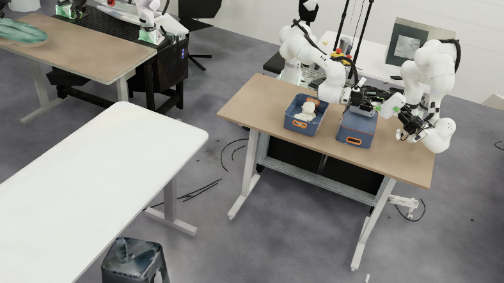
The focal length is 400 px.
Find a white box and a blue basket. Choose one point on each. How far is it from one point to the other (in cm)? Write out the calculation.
White box: pixel (384, 112), depth ≈ 207.8 cm
Blue basket: pixel (362, 126), depth ≈ 218.2 cm
Gap across the image ≈ 10.2 cm
Depth gap = 218.2 - 207.8 = 10.4 cm
Total distance = √(gap across the image² + depth gap²) = √(10.2² + 10.4²) = 14.6 cm
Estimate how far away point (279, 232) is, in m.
2.87
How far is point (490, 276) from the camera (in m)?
2.77
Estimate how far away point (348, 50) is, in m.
2.98
